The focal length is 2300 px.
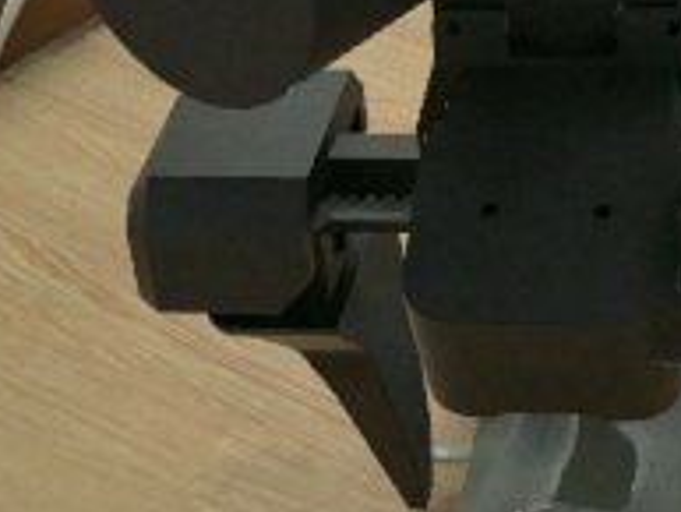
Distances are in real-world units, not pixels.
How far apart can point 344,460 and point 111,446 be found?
0.064 metres

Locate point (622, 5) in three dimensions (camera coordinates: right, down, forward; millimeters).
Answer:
(51, -45, 414)

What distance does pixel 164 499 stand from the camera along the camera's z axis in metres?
0.590

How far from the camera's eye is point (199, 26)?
36.4 cm

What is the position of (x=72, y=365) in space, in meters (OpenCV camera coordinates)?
(-0.075, 0.031, 0.648)

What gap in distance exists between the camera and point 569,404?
408mm

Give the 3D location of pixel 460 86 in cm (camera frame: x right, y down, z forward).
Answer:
(2.2, -3.1, 42.3)

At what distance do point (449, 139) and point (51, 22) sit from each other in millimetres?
422

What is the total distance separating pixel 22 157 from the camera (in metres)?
0.756

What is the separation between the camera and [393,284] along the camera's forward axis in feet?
1.674

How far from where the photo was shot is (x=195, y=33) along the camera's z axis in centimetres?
36.6

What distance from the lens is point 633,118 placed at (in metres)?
0.411

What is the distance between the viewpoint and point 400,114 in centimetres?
75.6

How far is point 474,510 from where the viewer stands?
19.54 inches

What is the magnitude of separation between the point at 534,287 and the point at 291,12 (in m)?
0.074
